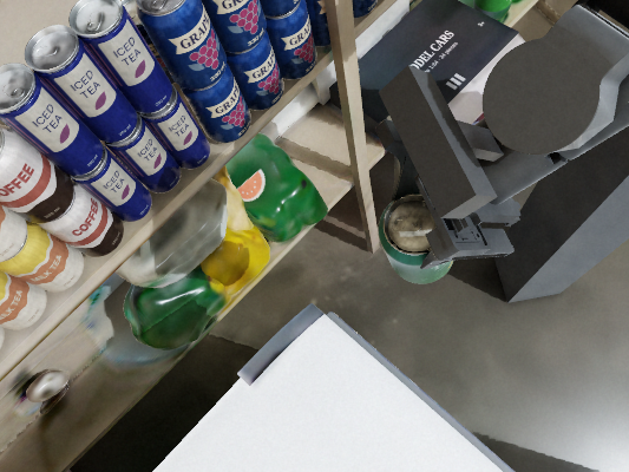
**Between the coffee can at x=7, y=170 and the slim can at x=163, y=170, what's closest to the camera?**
coffee can

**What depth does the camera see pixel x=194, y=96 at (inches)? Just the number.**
24.7

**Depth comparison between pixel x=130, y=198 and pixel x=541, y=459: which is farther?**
pixel x=541, y=459

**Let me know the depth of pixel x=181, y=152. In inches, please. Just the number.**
26.3

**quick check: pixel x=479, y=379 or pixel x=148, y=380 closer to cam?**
pixel x=148, y=380

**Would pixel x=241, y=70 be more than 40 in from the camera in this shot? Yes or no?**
No.

